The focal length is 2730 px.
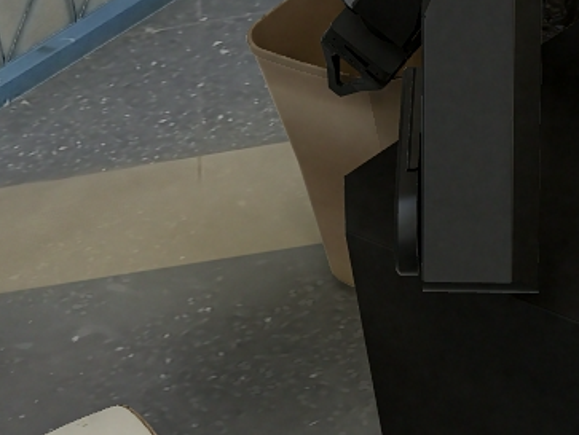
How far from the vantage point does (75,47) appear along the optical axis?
9.927 ft

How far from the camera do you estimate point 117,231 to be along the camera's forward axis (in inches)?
106.60

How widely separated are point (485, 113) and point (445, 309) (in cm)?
23.5

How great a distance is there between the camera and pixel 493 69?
1.934 m

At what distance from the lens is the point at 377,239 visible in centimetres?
215.4

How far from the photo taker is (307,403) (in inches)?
94.64

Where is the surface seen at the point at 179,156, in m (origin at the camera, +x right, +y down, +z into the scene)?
(-0.114, -0.063, 2.814)

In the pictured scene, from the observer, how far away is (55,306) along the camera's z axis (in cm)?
260.9

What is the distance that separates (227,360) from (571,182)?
1.455ft

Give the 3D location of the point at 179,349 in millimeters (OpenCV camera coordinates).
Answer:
(-101, 122, 2511)

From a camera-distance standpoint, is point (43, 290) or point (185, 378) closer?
point (185, 378)

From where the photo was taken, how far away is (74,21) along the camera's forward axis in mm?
3065

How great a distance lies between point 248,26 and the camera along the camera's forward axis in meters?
3.037

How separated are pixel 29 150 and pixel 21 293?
0.921 feet

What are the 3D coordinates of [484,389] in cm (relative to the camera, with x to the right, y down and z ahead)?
(15.3, 13.5, 213.9)

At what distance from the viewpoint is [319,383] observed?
242.8 cm

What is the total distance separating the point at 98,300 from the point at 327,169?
291 millimetres

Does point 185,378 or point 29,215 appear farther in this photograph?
point 29,215

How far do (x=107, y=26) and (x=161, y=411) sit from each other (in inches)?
29.08

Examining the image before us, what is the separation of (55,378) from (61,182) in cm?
35.7
